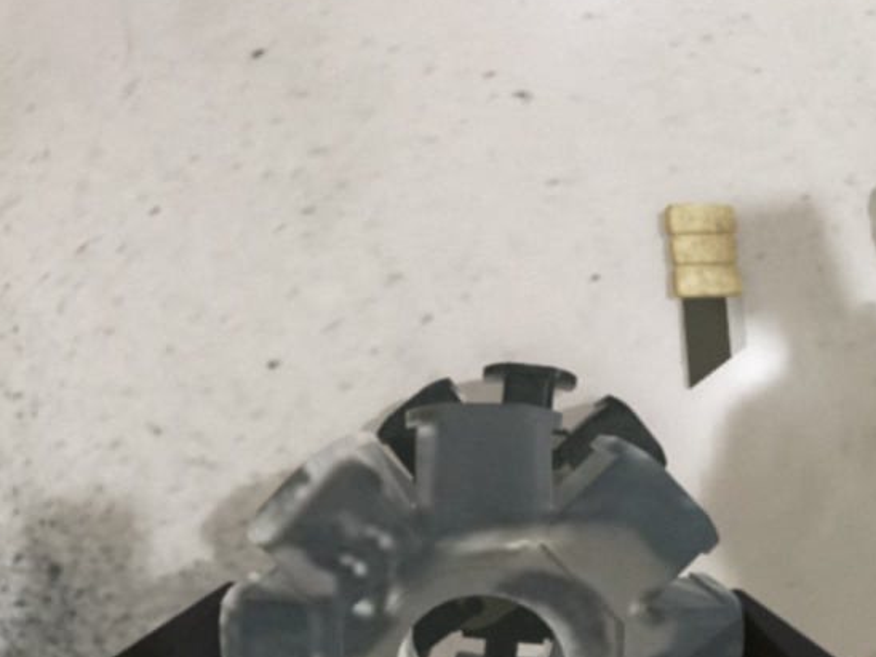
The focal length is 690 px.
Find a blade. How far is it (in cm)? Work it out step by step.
Pixel: (699, 277)
Opposite edges: (698, 204), (717, 367)
Size in the image = √((717 − 698)² + (367 − 204)²) = 164 px
Real size ≈ 4.5 cm
Distance = focal length × real size / size in the image = 690 × 4.5 / 164 = 18.9 cm
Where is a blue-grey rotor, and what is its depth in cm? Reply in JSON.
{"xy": [339, 515], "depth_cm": 9.2}
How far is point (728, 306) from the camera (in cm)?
18.2
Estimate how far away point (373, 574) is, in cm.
9.2
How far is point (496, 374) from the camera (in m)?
0.159
